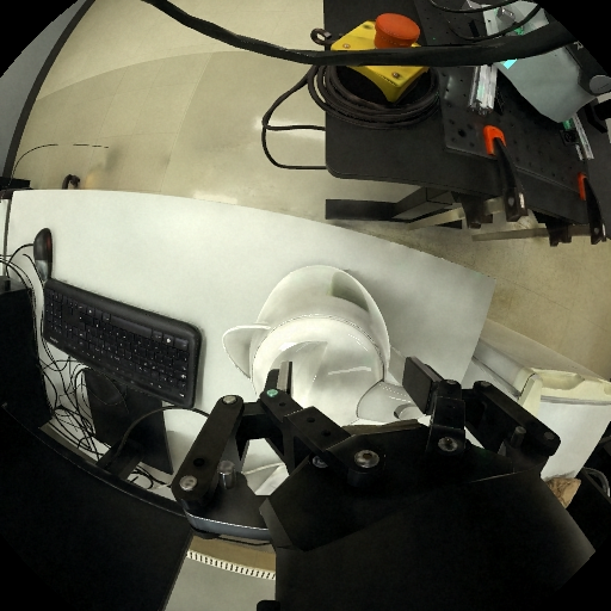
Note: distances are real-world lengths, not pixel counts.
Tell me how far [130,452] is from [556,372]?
85.5 centimetres

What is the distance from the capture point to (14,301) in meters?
0.36

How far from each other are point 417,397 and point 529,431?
0.07m

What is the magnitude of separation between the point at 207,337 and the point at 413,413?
33.6 cm

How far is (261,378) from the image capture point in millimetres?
192

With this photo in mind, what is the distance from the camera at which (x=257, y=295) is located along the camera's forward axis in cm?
39.3

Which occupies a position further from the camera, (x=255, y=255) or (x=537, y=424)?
(x=255, y=255)

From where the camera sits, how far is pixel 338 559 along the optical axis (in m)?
0.03

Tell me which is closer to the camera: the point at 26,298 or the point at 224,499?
the point at 224,499

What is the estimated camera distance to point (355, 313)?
7.92 inches

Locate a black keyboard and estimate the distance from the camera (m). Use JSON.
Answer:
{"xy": [159, 358], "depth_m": 0.403}

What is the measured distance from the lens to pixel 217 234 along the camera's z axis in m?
0.38

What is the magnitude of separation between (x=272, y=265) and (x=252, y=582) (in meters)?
0.74

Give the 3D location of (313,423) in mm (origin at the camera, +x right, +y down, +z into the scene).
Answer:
(3, 40, 82)

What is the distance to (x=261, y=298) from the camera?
1.293 feet

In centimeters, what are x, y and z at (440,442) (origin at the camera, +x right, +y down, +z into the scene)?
(4.0, 4.1, 6.4)

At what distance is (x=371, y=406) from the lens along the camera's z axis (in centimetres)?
18.9

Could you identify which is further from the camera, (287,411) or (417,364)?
(417,364)
